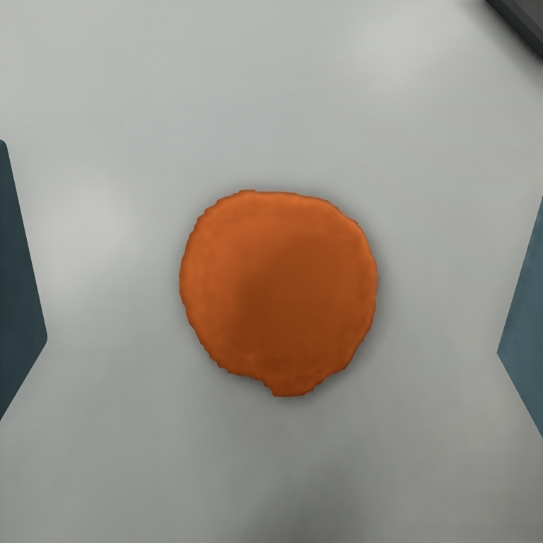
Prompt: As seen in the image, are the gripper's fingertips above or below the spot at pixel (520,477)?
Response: Above.

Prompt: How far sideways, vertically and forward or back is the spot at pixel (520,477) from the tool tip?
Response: Right: 5.3 cm, down: 6.6 cm, forward: 2.1 cm.

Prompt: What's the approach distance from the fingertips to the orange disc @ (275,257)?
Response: 4.6 cm.

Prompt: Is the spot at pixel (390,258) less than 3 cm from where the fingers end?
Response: No.

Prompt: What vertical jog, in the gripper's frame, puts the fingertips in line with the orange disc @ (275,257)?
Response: Down: 2.5 cm.

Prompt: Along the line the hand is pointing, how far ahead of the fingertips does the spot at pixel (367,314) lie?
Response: 3.9 cm.

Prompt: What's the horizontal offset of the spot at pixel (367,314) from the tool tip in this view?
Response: Right: 2.0 cm.

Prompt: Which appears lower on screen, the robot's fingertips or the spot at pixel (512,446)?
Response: The spot at pixel (512,446).

